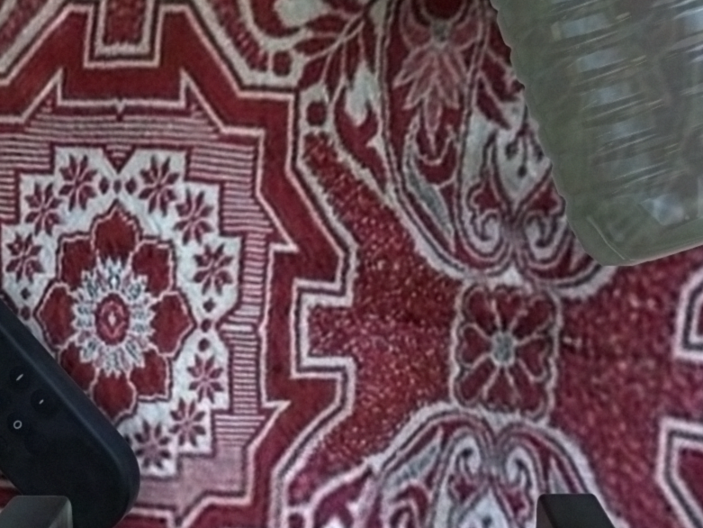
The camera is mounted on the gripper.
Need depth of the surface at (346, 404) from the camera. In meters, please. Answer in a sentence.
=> The distance from the camera to the surface at (346, 404) is 0.342 meters.
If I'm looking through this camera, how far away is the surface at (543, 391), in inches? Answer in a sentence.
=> Relative to the camera, the surface at (543, 391) sits at a depth of 12.3 inches.
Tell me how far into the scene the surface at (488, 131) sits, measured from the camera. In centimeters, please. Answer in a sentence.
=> Measured from the camera, the surface at (488, 131) is 31.1 centimeters away.
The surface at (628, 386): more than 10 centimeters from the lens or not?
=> yep
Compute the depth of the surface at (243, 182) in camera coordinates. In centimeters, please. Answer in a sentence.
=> From the viewpoint of this photo, the surface at (243, 182) is 33.0 centimeters away.
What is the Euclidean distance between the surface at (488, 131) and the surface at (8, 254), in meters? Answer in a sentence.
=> A straight line from the surface at (488, 131) to the surface at (8, 254) would be 0.157 meters long.
